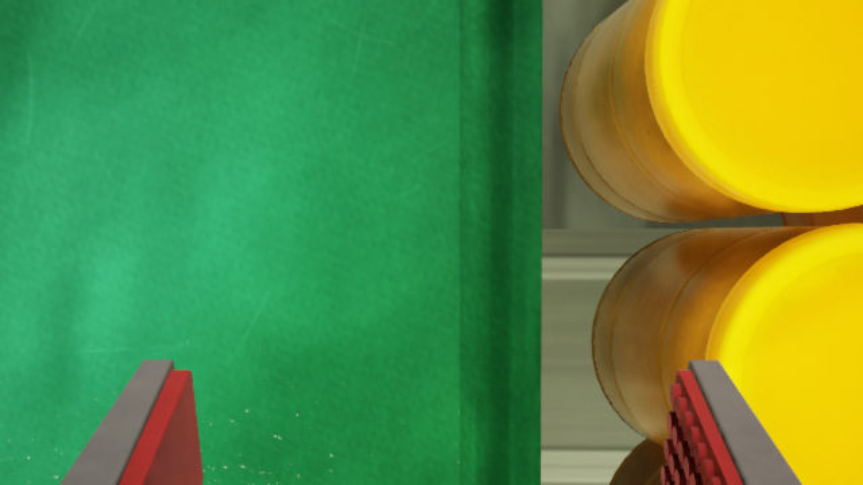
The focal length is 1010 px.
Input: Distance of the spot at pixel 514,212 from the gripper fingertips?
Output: 11.5cm
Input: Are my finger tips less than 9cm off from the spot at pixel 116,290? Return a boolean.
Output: False
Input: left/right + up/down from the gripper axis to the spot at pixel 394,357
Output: 1.1cm to the left, 6.0cm down
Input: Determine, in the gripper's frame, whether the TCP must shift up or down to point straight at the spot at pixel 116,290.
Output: Down
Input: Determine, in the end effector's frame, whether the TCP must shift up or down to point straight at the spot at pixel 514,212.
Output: Down
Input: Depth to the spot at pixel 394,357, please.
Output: 29.9cm
